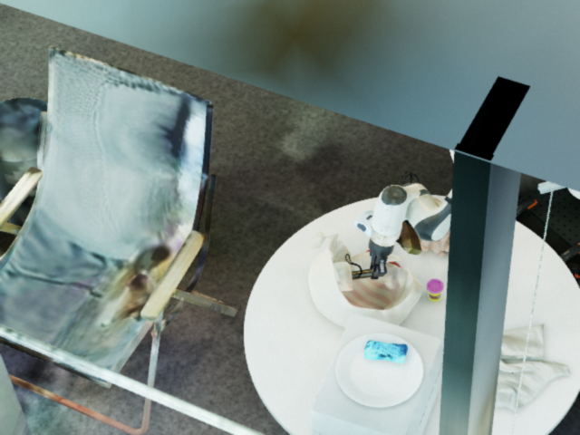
does the camera sit more than 2.6 m from the white box seen at (346,419)
(a) Yes
(b) No
Answer: (a)
How far away from the viewer does the surface at (393,256) sit?
(a) 4.08 m
(b) 2.58 m
(c) 10.21 m
(d) 6.46 m
Answer: (a)
What is the distance between the camera and the white plate seen at (377,381)?
(a) 2.14 m
(b) 3.68 m
(c) 1.24 m
(d) 6.33 m
Answer: (b)
Which of these is closer to the viewer: the surface at (281,343) or the surface at (569,181)?
(a) the surface at (281,343)
(b) the surface at (569,181)
Answer: (b)
The surface at (302,288) is how far from the camera?
(a) 4.10 m
(b) 6.13 m
Answer: (a)
Estimate the real-world distance between the white plate seen at (377,381) and the white box seen at (346,419).
(a) 0.09 m
(b) 0.23 m
(c) 0.05 m
(d) 0.14 m
Answer: (d)
Give me the depth of the surface at (513,364).
(a) 2.49 m
(b) 3.85 m
Answer: (b)
What is the depth value of the surface at (525,246)?
(a) 1.94 m
(b) 4.15 m
(c) 0.91 m
(d) 8.87 m
Answer: (b)
